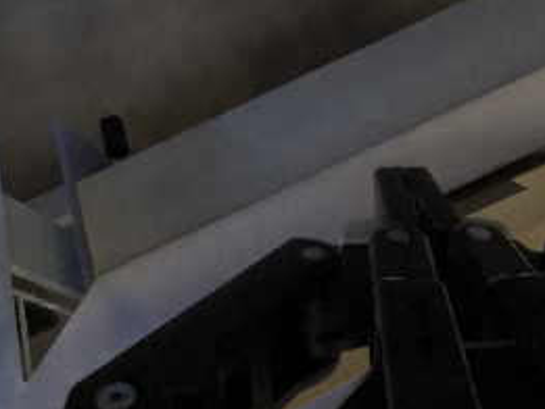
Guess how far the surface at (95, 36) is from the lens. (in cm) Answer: ~73.3 cm.
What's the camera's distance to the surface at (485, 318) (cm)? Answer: ~11.1 cm.
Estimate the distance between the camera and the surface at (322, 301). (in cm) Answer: ~12.1 cm.
